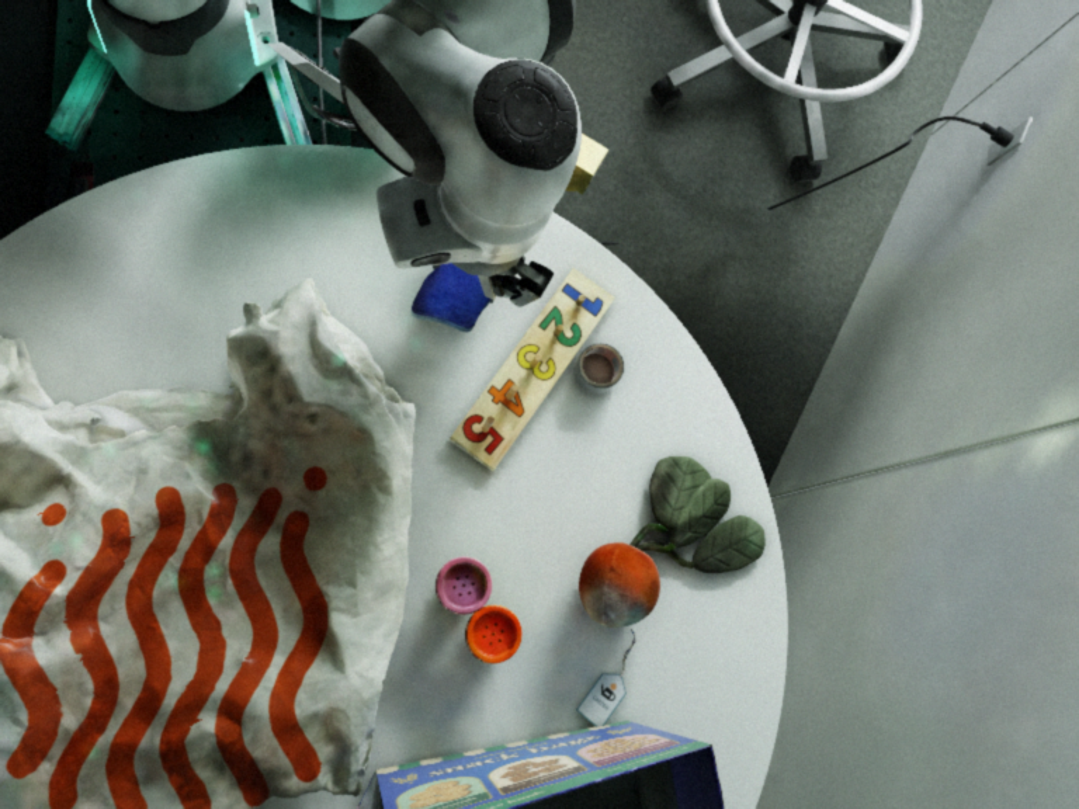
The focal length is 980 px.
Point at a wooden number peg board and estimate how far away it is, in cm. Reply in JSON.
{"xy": [531, 385], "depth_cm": 97.1}
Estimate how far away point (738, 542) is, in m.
0.976
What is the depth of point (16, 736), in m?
0.774
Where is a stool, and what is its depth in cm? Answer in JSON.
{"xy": [800, 16], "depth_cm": 216.0}
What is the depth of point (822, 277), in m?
2.252
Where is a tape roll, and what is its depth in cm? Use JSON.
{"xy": [616, 360], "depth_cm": 98.5}
